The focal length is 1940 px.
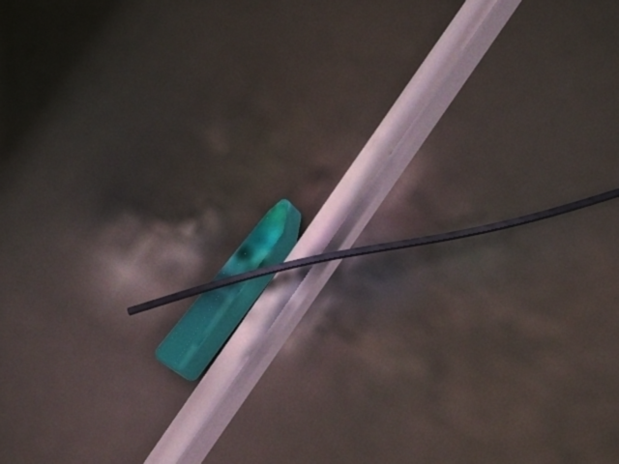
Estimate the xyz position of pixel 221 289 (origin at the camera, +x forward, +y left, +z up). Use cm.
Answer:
(92.3, 4.2, -2.7)

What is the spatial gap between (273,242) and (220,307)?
40 mm

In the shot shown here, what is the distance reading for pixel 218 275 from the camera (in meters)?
0.927

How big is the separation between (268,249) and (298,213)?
29 mm

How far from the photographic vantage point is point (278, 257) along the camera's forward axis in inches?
36.72

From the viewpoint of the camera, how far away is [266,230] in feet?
3.038

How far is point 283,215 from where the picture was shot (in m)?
0.927

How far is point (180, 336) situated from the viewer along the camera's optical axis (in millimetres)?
922

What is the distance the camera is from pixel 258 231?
927mm

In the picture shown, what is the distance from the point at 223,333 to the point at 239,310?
0.043 feet

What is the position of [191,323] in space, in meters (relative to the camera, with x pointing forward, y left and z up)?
(0.922, 0.056, -0.043)

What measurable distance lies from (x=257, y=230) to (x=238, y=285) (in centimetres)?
2.8

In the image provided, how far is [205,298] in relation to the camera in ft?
3.033

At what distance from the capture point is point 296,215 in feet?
3.079

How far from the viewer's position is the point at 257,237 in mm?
926

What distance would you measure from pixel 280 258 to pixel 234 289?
30 millimetres

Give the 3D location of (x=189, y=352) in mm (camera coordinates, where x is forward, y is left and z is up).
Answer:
(918, 57, -57)
